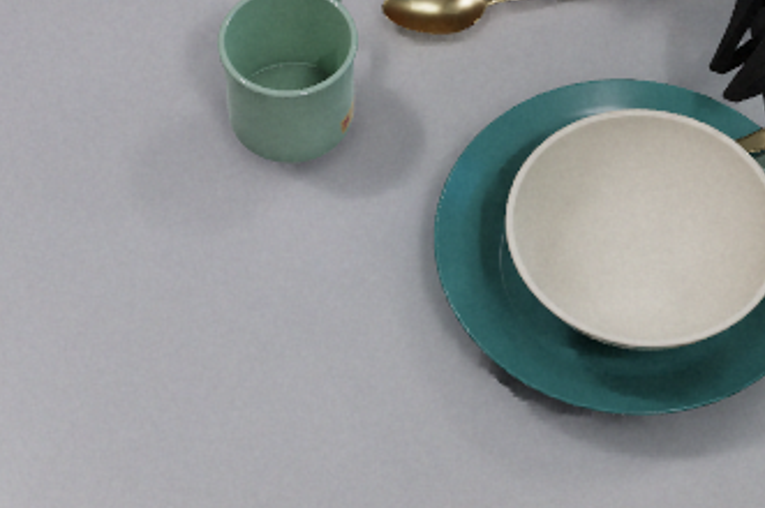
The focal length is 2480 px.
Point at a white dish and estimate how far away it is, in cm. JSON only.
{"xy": [643, 234], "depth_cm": 157.1}
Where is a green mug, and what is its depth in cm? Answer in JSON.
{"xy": [303, 102], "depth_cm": 155.5}
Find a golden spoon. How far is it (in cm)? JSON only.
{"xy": [444, 8], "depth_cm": 169.4}
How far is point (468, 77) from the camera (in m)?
1.661
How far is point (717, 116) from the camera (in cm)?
161.2
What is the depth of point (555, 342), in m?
1.533
